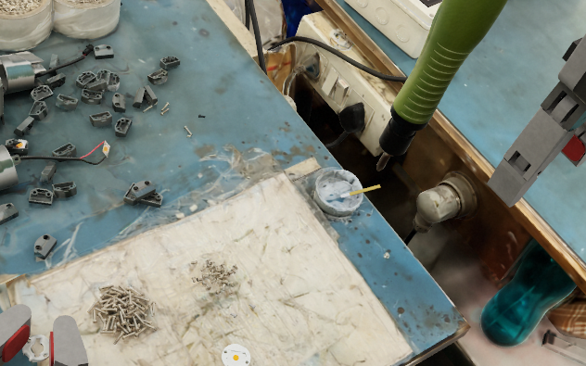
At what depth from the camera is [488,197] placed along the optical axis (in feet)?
3.66

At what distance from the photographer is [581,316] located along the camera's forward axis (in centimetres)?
134.4

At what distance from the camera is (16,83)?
91.6 cm

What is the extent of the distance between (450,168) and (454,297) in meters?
0.29

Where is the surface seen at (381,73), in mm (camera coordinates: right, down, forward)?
(129, -159, 1151)

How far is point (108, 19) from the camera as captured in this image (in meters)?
1.02

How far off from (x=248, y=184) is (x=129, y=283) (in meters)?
0.19

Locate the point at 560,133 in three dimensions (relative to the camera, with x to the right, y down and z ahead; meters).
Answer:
(0.255, -0.047, 0.749)

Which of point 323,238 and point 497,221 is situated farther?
point 497,221

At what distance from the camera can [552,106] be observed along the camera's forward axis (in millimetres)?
753

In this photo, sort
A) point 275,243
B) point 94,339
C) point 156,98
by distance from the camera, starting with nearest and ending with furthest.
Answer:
point 94,339, point 275,243, point 156,98

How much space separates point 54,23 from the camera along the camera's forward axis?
3.321 ft

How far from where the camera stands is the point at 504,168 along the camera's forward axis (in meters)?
0.81

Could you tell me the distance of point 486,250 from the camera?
1155mm

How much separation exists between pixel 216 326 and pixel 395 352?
0.19m

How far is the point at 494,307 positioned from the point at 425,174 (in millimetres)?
253

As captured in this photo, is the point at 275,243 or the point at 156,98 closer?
the point at 275,243
